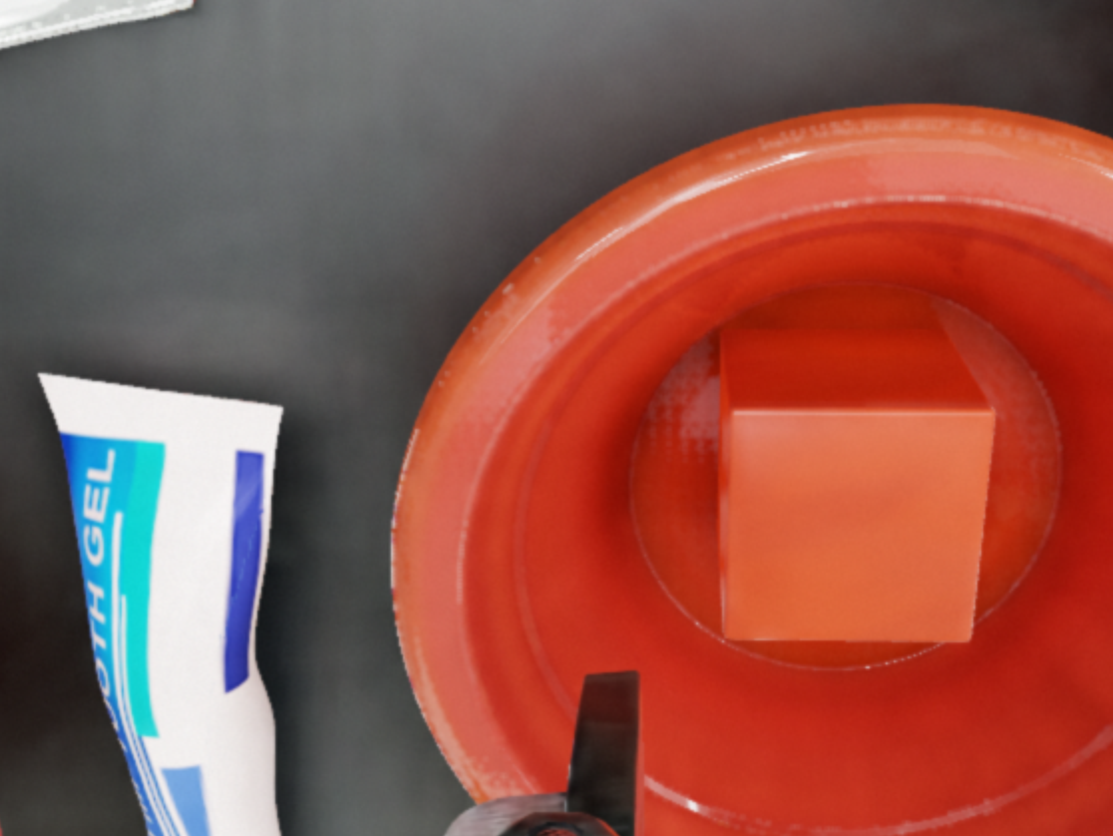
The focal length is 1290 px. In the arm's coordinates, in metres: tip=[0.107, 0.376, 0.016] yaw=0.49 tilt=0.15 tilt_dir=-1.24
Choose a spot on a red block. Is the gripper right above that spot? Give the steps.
Red block: at (804, 416)
Where the gripper would land: (835, 495)
Gap right in the picture ~ -0.006 m
Gap up in the picture ~ 0.014 m
Picture right, in the arm's axes = (cos(yaw), sin(yaw)) = (cos(0.49), sin(0.49)) = (0.882, 0.471)
Picture up, in the arm's axes = (-sin(yaw), cos(yaw)) = (-0.471, 0.882)
Move = gap right * picture right + gap up * picture up = -0.006 * (0.882, 0.471) + 0.014 * (-0.471, 0.882) = (-0.012, 0.010) m
Target = tip + move = (0.107, 0.376) + (-0.012, 0.010) = (0.095, 0.386) m
Length of the move = sqrt((-0.012)**2 + 0.010**2) = 0.016 m
Lined up (within 0.02 m)? 0.016 < 0.02, so yes
